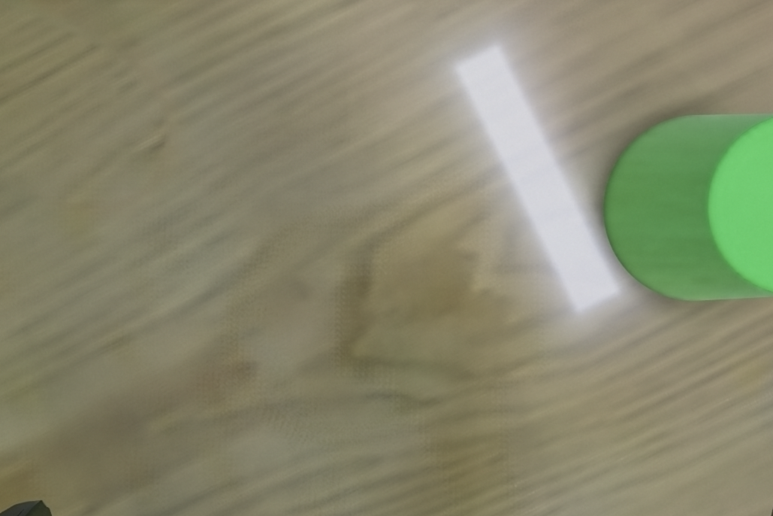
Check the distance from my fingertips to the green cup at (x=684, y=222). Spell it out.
one hundred forty-six millimetres
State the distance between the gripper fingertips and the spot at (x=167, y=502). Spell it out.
two hundred twenty-three millimetres
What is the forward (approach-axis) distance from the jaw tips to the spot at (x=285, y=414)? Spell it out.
one hundred sixty-eight millimetres
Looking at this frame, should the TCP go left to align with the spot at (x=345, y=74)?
yes
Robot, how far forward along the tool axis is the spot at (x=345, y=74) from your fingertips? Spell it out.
two hundred thirteen millimetres
